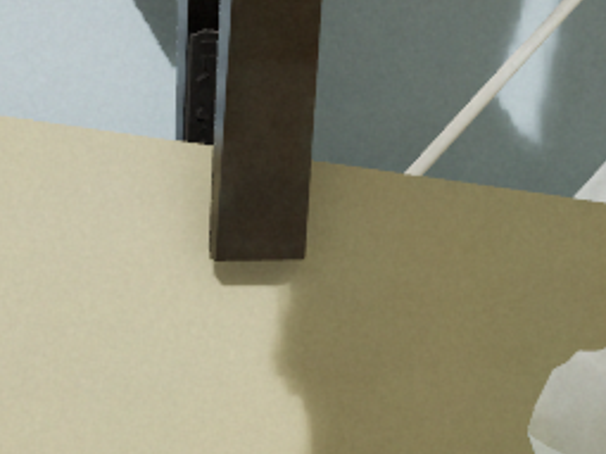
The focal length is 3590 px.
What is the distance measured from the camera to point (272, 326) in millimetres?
862

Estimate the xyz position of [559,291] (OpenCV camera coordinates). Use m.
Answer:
(0.064, 0.016, 0.893)

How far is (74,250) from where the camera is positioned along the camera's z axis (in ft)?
2.79

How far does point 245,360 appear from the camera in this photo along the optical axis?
85.7cm

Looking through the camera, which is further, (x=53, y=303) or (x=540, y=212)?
(x=540, y=212)

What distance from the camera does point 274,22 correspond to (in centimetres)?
85.0

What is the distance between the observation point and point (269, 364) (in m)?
0.86

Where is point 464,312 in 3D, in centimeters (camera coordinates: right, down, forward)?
(4.0, 2.1, 88.2)

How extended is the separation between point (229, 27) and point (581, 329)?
122 millimetres

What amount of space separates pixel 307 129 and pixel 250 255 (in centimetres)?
3.3

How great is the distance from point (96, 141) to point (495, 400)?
11.7 centimetres

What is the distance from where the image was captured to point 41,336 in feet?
2.75

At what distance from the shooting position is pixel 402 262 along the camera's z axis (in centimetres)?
88.0

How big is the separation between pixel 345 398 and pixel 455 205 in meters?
0.06

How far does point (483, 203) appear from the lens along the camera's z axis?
0.89m
